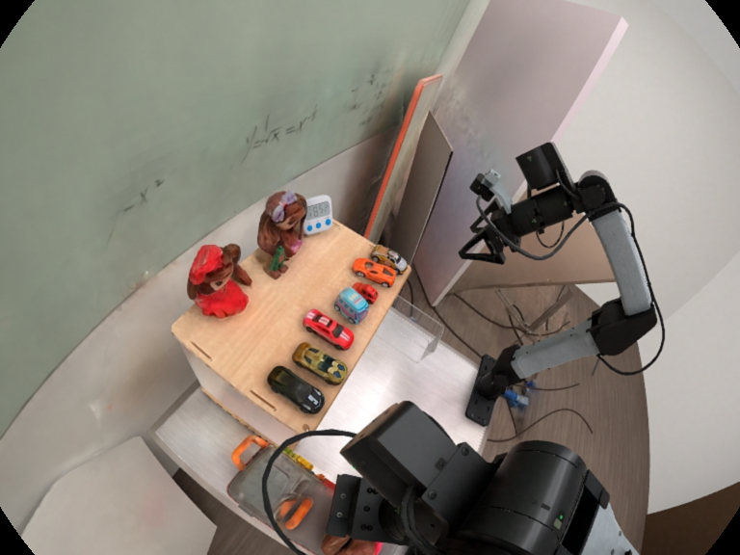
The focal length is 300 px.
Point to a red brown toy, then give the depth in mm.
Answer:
(216, 298), 333 mm

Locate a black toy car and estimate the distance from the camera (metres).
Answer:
(299, 397), 0.298 metres

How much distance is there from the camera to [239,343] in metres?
0.330

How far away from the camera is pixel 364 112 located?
0.851 meters

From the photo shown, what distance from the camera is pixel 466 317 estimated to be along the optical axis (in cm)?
183.0

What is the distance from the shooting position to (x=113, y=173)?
25.7cm

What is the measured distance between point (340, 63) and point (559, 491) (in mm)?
763

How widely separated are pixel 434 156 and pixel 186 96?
3.233 feet

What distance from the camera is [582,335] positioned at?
0.443 m

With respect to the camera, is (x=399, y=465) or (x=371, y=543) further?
(x=371, y=543)

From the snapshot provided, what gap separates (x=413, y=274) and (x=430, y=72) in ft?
3.950

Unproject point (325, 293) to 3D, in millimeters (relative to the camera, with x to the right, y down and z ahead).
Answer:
(-63, 22, 419)

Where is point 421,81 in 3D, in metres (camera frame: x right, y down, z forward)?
(0.152, -0.579, 0.746)

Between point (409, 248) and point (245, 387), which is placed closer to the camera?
point (245, 387)

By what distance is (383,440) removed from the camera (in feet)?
0.515

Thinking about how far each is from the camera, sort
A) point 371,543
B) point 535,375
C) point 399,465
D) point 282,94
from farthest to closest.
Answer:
point 535,375 > point 282,94 > point 371,543 > point 399,465

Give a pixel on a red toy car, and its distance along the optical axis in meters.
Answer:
(328, 332), 0.362 meters

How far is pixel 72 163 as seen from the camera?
0.193 metres

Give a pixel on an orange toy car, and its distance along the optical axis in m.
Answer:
(359, 267), 0.455 m

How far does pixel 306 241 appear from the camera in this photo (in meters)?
0.471

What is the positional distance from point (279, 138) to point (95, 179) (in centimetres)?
39.2
